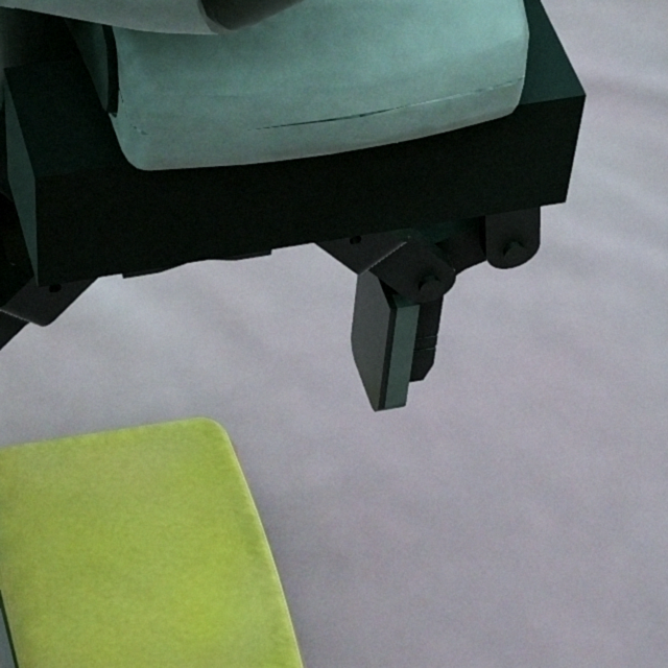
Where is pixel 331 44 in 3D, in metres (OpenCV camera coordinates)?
(0.000, -0.043, 0.387)

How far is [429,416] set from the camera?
782mm

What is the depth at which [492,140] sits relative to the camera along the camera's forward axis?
1.377 ft

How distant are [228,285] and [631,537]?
0.15 m

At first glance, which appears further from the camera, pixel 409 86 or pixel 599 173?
pixel 599 173

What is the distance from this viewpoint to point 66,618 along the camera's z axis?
68.5 cm

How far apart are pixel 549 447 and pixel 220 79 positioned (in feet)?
1.34

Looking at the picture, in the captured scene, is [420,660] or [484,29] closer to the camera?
[484,29]

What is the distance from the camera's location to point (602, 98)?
875 millimetres

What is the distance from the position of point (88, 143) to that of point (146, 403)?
0.38 m

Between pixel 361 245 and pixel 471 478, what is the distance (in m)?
0.25

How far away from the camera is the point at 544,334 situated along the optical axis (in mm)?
806

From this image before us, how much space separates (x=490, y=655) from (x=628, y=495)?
73 millimetres

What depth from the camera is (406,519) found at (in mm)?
756

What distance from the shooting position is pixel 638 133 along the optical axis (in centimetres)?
86.6

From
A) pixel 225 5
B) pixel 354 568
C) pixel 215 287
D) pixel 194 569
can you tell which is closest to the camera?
pixel 225 5

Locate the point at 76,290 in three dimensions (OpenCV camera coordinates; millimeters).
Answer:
(-51, -9, 511)

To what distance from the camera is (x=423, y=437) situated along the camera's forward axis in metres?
0.78

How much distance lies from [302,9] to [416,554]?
378 millimetres

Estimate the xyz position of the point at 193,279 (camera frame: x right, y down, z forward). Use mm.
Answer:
(-44, -17, 812)

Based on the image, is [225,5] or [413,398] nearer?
[225,5]

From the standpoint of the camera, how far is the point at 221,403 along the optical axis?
78.0 cm

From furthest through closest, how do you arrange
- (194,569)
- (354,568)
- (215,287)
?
(215,287), (354,568), (194,569)
